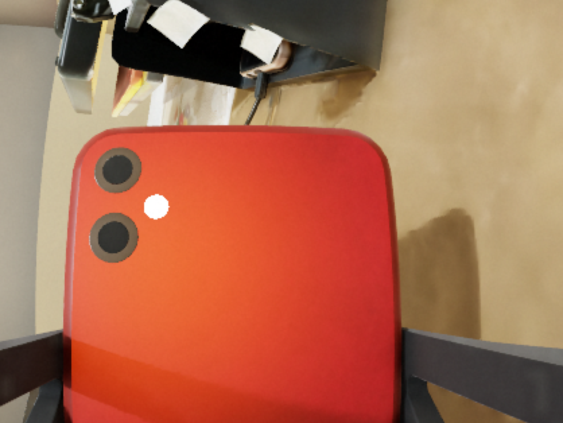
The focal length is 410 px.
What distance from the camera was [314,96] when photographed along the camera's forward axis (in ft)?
0.83

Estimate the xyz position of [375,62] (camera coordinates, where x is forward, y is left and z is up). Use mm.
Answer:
(195, -48, 74)

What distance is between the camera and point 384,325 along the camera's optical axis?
8.9cm

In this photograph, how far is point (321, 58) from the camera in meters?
0.23

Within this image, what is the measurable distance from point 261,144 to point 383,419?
6.9 cm

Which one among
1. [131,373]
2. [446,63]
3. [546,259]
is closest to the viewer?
[131,373]

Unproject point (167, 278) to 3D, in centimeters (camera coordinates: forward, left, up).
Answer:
(8.5, 2.4, -1.4)

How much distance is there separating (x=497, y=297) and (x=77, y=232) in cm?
13.1

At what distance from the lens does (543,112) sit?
117 mm

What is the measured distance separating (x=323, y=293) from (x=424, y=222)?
0.09 metres

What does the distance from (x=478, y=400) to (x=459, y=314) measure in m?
0.09

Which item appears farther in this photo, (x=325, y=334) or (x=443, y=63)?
(x=443, y=63)

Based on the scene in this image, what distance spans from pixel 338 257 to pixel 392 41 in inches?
5.62

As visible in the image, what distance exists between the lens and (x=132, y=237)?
0.09 metres

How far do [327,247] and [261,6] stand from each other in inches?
4.85

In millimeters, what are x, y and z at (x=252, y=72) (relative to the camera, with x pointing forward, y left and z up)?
(295, 19, 104)

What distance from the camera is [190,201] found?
90 mm

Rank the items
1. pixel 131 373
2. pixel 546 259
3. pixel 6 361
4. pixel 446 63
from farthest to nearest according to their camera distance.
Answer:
pixel 446 63, pixel 546 259, pixel 131 373, pixel 6 361

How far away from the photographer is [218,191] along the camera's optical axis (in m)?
0.09

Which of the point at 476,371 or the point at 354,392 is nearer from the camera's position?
the point at 476,371

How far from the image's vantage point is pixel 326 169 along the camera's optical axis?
0.316ft

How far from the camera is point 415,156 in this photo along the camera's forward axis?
0.564ft
